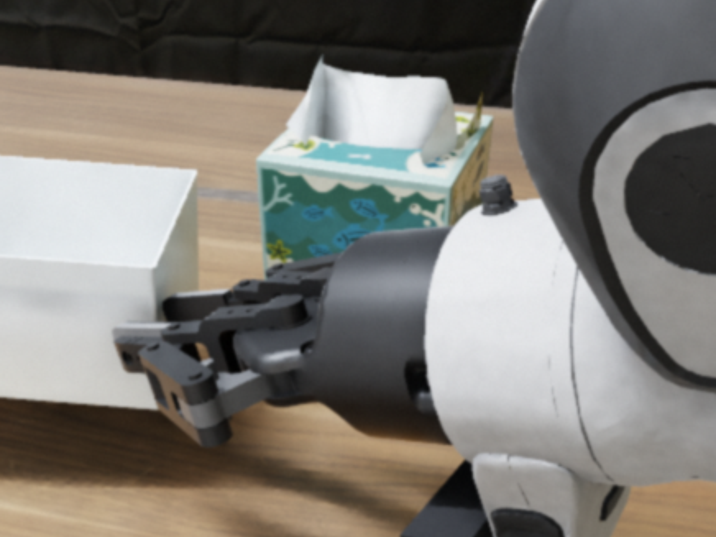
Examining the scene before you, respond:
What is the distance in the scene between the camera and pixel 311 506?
0.45 meters

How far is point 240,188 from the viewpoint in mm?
768

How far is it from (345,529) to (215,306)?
0.13 metres

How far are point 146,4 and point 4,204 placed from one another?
52.7 cm

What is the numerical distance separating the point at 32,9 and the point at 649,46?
0.96 meters

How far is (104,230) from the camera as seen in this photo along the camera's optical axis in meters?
0.51

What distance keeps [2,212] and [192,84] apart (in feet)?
1.68

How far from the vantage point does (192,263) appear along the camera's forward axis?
1.631 feet

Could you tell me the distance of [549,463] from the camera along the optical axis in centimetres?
26.3

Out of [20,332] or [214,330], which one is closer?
[214,330]

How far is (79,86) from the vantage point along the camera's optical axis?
0.98 m

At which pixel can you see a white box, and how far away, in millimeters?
[94,243], 512 millimeters

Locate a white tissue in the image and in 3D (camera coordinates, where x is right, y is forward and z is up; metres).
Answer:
(329,99), at (-0.017, 0.532, 0.098)

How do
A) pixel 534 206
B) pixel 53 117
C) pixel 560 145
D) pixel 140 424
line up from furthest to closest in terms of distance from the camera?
pixel 53 117 → pixel 140 424 → pixel 534 206 → pixel 560 145

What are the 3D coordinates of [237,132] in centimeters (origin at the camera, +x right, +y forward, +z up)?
(-11.6, 87.4, 13.1)

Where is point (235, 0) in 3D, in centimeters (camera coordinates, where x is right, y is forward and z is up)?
(-12.7, 94.6, 27.7)

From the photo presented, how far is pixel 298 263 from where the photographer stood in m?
0.41

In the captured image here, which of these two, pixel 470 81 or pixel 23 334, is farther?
pixel 470 81

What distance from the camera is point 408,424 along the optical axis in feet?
0.97
